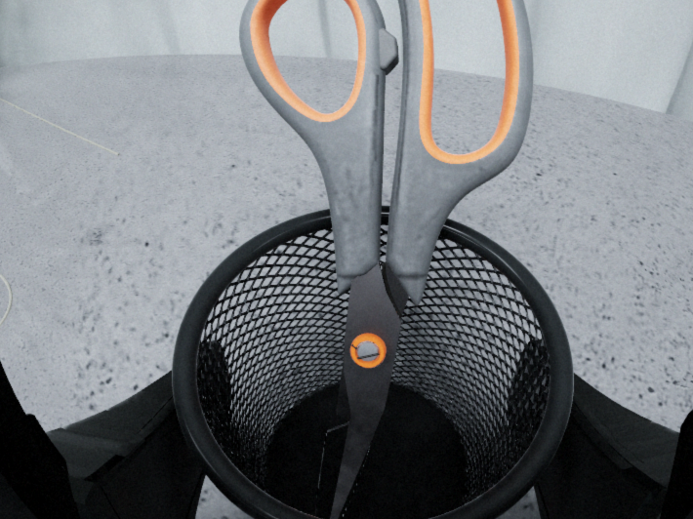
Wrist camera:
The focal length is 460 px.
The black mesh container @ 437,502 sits 157 mm from the camera.
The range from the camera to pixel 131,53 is 458 mm.
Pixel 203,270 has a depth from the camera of 240 mm.
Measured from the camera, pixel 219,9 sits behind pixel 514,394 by 294 mm.
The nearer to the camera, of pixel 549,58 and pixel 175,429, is pixel 175,429.
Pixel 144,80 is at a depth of 384 mm.
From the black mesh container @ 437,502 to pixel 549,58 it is 376 mm.
